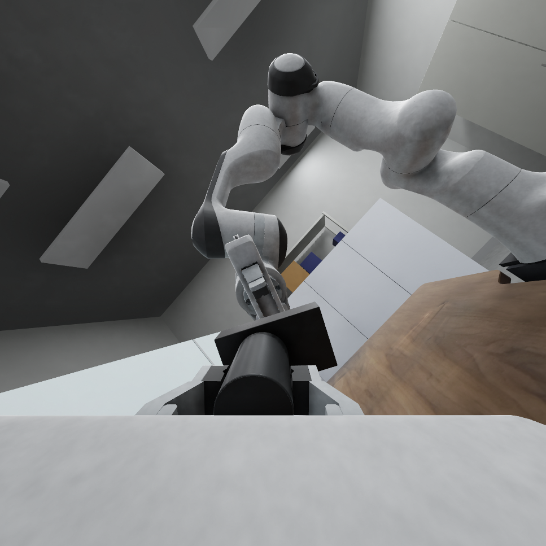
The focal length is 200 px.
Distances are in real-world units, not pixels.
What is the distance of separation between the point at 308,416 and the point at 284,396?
2.5cm

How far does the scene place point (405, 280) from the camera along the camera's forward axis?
49.40 inches

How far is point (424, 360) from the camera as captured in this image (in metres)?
0.42

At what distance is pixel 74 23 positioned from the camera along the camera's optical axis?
3.514 ft

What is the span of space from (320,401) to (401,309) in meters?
0.88

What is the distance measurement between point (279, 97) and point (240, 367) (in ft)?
1.95

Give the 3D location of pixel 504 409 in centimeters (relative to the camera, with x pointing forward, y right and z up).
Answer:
(22.6, 27.8, -16.3)

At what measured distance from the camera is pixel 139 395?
15.37 inches

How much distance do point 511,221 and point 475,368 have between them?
29.0cm

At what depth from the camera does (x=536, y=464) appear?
0.05 metres

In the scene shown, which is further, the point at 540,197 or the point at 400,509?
the point at 540,197

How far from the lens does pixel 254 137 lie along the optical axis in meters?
0.43

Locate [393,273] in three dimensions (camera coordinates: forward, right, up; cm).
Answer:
(128.0, 80.4, 0.5)

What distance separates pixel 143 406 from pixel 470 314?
58.0 cm

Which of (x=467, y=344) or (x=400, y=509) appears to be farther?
(x=467, y=344)

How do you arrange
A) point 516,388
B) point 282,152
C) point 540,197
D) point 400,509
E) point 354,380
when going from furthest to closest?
point 354,380 > point 282,152 > point 540,197 > point 516,388 > point 400,509

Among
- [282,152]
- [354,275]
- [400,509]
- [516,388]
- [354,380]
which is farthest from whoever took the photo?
[354,275]

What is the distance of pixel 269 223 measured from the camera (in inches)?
14.55

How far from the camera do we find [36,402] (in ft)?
0.94

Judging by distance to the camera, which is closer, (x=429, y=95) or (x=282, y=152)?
(x=429, y=95)

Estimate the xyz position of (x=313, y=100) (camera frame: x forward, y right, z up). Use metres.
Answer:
(0.484, 0.100, 0.432)

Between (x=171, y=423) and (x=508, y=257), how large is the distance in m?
0.69

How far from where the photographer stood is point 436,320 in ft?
1.65
